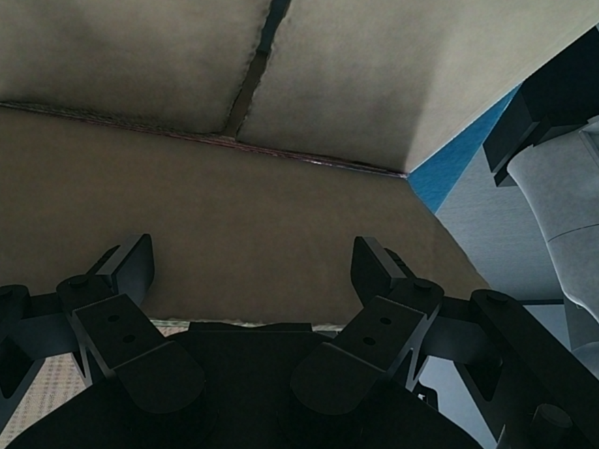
Input: More than 200 mm between the camera and the point at (277, 324)? Reply YES or NO.
Output: NO
Input: Find the distance between the point at (141, 300) and the point at (26, 52). Answer in millimetres. Just the number.
Output: 161
Input: distance camera the point at (162, 14)
Answer in millimetres. Just the number.
Output: 165
Input: Depth to the point at (141, 300), please. Answer in millimetres. Just the number.
Output: 126
Input: Which sits in front relative to the camera, the point at (9, 231) or the point at (26, 52)?
Output: point at (9, 231)
Input: Please tell me the depth of the point at (292, 244) as seen from the camera. Answer in millimetres. Just the number.
Output: 190
